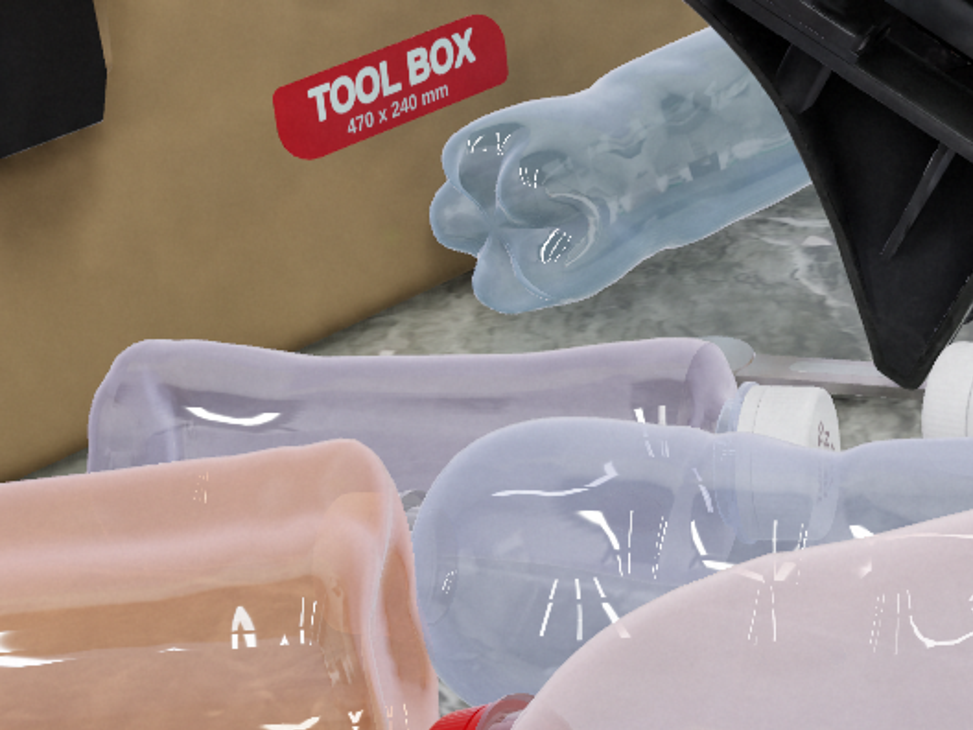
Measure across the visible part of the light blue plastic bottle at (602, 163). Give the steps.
Real size ≈ 5.2 cm
Opposite edges: (568, 95), (649, 257)
Apparent size = √((649 - 568)² + (257 - 95)²) = 181 px
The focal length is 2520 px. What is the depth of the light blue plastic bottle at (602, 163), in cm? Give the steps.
Depth = focal length × real size / apparent size = 2520 × 5.2 / 181 = 72.4 cm
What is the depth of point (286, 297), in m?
0.708
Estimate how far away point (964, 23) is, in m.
0.557
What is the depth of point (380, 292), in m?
0.733
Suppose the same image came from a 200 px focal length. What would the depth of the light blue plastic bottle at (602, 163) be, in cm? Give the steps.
Depth = focal length × real size / apparent size = 200 × 5.2 / 181 = 5.7 cm
